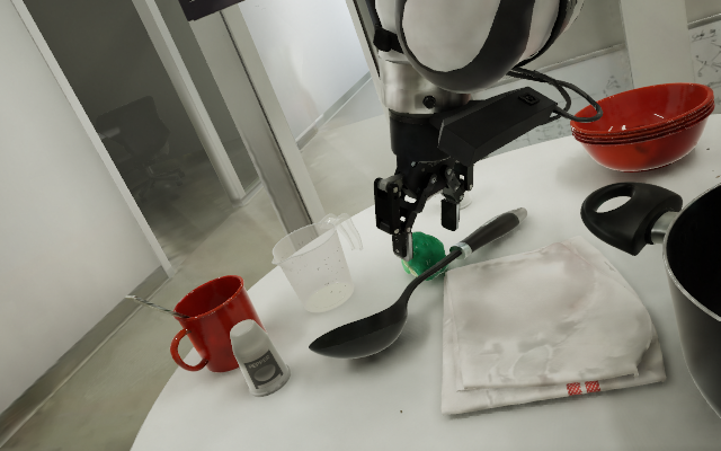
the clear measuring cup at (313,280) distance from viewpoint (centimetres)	63.1
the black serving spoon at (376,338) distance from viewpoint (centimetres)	51.1
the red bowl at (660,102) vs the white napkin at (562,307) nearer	white napkin
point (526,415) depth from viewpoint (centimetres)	41.0
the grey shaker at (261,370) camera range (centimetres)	53.9
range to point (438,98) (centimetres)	50.0
